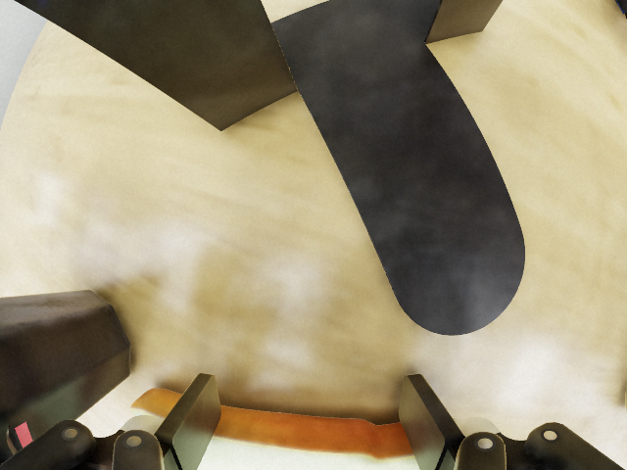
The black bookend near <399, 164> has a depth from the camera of 83 mm.
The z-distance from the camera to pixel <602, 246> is 72 mm.
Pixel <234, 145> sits 93 mm from the camera.
